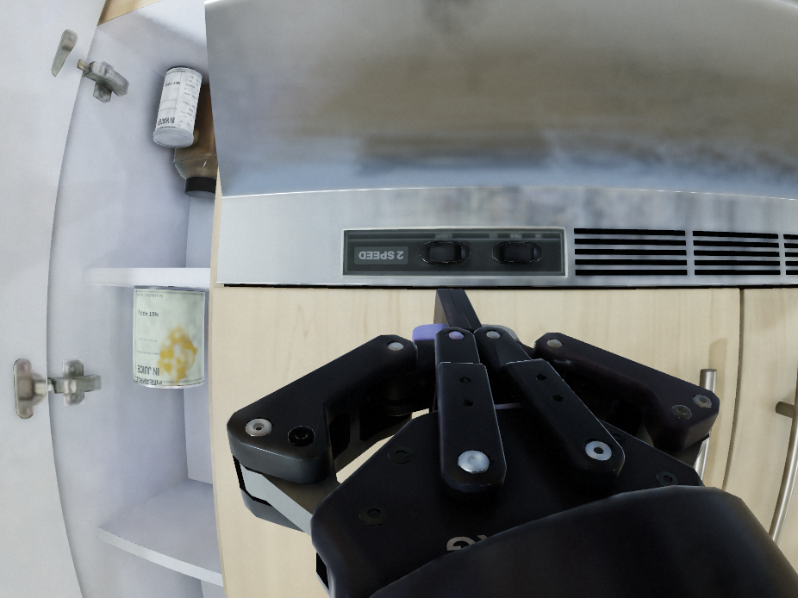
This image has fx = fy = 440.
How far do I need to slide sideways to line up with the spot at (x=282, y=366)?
Left by 9.1 cm
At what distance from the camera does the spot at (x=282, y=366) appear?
Roughly 29.0 cm
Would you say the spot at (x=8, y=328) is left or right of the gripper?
Left
